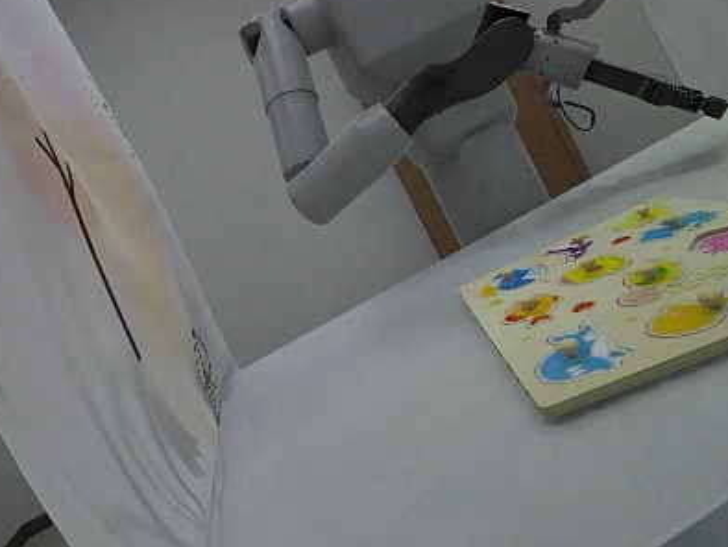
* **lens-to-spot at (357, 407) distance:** 17.3 inches.
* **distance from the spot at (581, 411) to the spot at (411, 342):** 9.3 inches.
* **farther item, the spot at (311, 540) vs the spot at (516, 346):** The spot at (516, 346).
